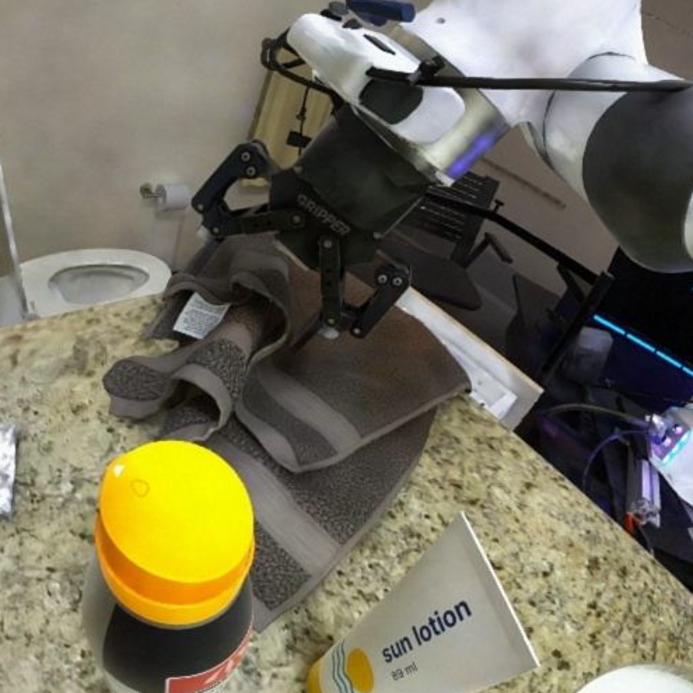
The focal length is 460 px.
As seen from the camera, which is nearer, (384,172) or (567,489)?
(384,172)

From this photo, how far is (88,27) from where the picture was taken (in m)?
0.97

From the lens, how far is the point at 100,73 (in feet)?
3.62

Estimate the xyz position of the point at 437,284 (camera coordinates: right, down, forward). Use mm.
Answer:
(340, -230, 1688)

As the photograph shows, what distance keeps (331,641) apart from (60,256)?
1272 mm

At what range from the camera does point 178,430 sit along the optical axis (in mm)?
281

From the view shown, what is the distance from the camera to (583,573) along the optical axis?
1.125 feet

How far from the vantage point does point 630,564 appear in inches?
14.46

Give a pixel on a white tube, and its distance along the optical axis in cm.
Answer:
(429, 648), 13.8 cm

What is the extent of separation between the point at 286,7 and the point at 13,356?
1.67 meters

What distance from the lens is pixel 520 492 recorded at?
15.93 inches

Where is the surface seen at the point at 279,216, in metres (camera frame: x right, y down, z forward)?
(-0.041, -0.080, 0.274)

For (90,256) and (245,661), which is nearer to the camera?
(245,661)

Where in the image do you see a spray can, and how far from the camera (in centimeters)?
[140,620], 7.7 centimeters

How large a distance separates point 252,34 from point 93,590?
5.846ft

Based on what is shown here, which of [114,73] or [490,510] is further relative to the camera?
[114,73]

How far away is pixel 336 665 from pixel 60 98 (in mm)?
1522

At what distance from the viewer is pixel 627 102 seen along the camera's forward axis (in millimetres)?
163

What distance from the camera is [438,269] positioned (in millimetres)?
1827
